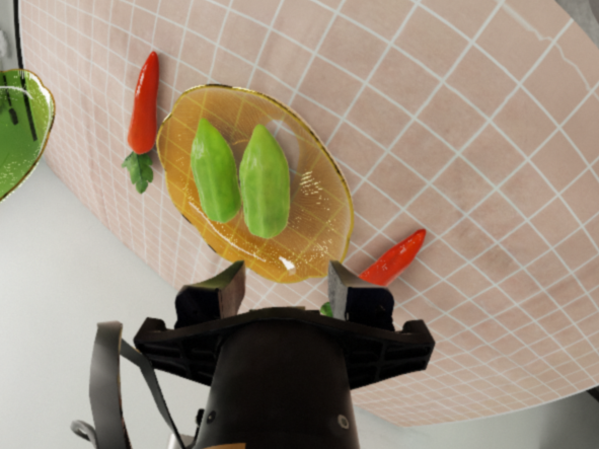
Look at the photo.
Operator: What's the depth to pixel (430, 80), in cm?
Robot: Pixel (430, 80) lies at roughly 19.3 cm from the camera.
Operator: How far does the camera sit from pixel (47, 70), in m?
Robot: Seen from the camera, pixel (47, 70) lies at a depth of 0.399 m.
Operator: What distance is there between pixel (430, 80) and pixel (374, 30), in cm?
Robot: Between pixel (430, 80) and pixel (374, 30), the distance is 5.6 cm.
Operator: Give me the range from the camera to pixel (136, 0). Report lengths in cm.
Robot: In this image, the depth of pixel (136, 0) is roughly 23.9 cm.
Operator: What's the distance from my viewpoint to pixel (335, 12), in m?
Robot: The distance between the lens and pixel (335, 12) is 0.185 m.
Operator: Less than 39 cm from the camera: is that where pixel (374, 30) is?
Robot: yep
